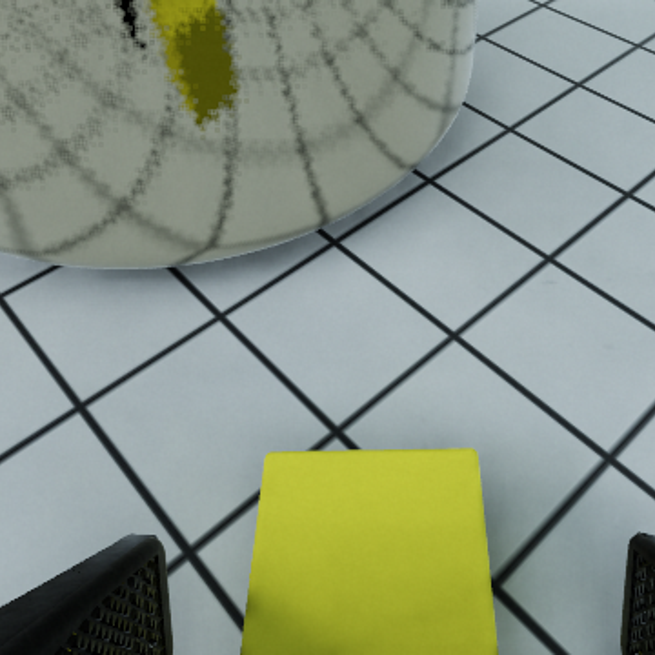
The spot at pixel 66,412 is positioned to the gripper's left.
Lining up the fingers on the spot at pixel 50,182 means moving them 3.0 in left and 2.5 in up.
In the gripper's frame, the spot at pixel 66,412 sits relative to its pointing line, up or down, at 0.4 in up.
The fingertips would draw even with the spot at pixel 66,412 after a forward move of 2.1 in.
